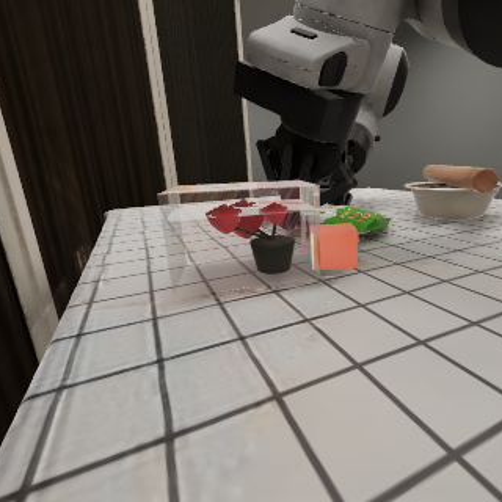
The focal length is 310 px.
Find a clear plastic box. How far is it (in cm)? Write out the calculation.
Location: (259, 248)
Edges: (164, 242), (319, 224)
Size in the image = sqrt((319 - 164)^2 + (242 - 224)^2) = 156 px
True size ≈ 10.6 cm
Depth = focal length * true size / size in the image = 310 * 10.6 / 156 = 21.1 cm
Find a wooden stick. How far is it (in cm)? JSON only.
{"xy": [472, 178], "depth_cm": 34.1}
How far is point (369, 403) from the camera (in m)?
0.115
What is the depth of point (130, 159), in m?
0.871
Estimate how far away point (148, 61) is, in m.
0.924
